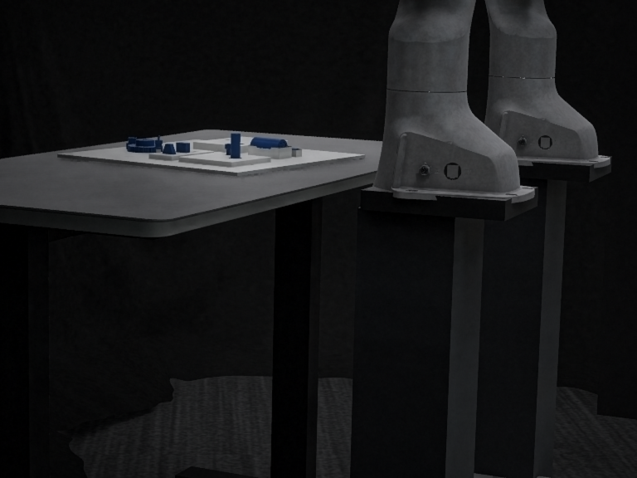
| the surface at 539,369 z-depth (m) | 2.50 |
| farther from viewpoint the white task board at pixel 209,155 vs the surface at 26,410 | white task board at pixel 209,155 |
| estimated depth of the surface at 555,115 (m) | 2.45 |
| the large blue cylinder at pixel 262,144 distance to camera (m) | 2.57 |
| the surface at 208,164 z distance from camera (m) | 2.44 |
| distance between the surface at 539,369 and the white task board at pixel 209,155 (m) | 0.66 |
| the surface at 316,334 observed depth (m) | 3.00 |
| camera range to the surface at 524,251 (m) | 2.48 |
